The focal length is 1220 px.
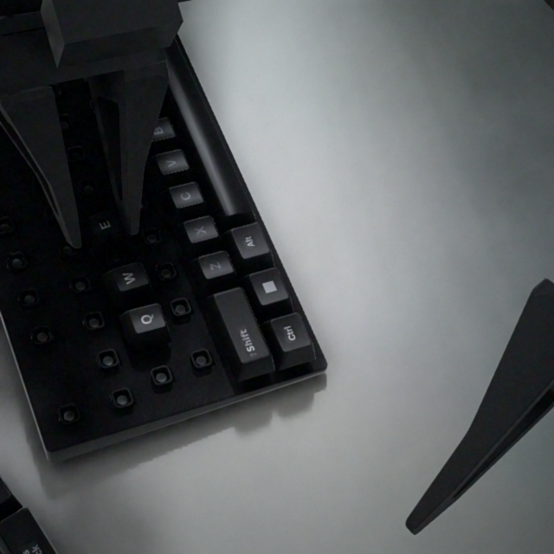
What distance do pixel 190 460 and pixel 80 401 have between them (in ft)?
0.17

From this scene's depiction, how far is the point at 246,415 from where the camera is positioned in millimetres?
528

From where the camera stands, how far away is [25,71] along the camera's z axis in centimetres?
47.4

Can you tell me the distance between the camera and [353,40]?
0.63 m

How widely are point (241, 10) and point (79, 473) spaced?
26.4cm

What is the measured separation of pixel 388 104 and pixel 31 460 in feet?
0.83

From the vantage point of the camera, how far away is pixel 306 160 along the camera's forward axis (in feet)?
1.95

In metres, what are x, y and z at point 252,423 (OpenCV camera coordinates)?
(-0.011, 0.063, 0.526)

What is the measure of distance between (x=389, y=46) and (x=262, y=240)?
15.2 centimetres

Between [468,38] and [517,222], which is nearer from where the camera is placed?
[517,222]

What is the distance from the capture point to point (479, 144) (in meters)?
0.61

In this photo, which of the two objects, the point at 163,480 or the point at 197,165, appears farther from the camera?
the point at 197,165

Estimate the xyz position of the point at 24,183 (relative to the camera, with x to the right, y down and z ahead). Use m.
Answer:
(-0.115, -0.043, 0.557)

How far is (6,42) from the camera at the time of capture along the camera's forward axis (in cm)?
46.8

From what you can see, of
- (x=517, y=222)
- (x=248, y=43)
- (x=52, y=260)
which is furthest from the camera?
(x=248, y=43)

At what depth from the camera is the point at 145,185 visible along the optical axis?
56.6cm

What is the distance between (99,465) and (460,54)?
0.29 m

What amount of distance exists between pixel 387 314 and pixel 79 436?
15.2 centimetres

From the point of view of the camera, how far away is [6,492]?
48.7 centimetres

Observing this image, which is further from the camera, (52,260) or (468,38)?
(468,38)

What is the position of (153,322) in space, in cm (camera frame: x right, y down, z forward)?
(-5.2, 1.9, 51.6)

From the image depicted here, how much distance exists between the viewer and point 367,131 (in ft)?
1.99

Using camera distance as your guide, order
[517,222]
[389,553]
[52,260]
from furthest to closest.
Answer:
[517,222] > [52,260] > [389,553]
